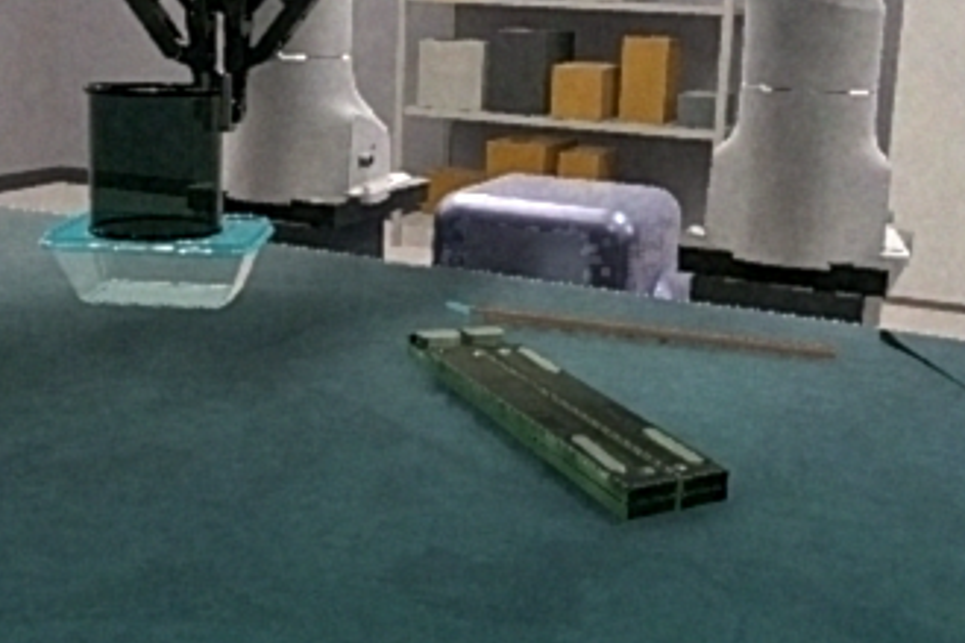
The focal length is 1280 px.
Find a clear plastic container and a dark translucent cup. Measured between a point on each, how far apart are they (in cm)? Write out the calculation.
Clear plastic container: pixel (197, 280), depth ~ 86.1 cm
Dark translucent cup: pixel (174, 136), depth ~ 78.3 cm
Difference in the image plane ~ 9.2 cm
Depth difference = 86.1 - 78.3 = 7.8 cm
Total distance = sqrt(difference in the image plane**2 + depth difference**2) = sqrt(9.2**2 + 7.8**2) = 12.1 cm
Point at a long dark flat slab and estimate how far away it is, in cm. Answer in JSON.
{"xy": [582, 433], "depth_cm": 61.5}
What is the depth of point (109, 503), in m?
0.545
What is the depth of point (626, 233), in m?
1.182
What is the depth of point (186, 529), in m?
0.522
